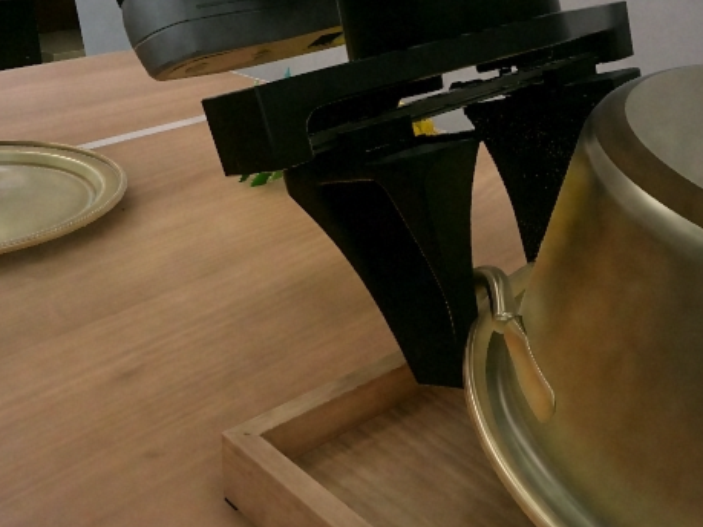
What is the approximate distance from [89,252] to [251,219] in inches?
3.32

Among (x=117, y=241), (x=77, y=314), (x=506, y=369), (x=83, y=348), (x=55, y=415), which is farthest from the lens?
(x=117, y=241)

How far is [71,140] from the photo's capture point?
1.830 ft

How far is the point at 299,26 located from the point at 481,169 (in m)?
0.27

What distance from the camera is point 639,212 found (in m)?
0.15

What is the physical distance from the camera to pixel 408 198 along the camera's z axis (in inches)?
8.00

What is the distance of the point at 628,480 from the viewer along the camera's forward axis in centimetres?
16.0

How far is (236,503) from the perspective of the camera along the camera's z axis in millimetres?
247

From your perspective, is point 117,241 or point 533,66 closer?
point 533,66

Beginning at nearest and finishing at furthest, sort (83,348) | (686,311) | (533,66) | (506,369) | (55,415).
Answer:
(686,311)
(506,369)
(533,66)
(55,415)
(83,348)

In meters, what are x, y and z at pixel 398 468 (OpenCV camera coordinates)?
(0.014, 0.061, 0.253)

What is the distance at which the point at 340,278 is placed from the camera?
0.39 metres

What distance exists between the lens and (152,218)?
1.460ft

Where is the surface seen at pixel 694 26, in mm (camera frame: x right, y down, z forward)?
(180, -124, 449)

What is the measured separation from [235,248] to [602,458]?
0.897ft

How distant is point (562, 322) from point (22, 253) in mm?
303

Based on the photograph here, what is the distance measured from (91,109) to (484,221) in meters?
0.32

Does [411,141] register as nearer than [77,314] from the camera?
Yes

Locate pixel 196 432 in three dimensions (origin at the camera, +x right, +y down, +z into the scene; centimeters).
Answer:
(-5.1, 5.6, 28.3)

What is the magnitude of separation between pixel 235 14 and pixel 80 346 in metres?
0.15

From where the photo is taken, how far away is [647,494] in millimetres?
158

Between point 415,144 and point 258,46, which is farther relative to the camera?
point 258,46

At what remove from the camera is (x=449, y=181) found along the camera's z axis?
0.20m
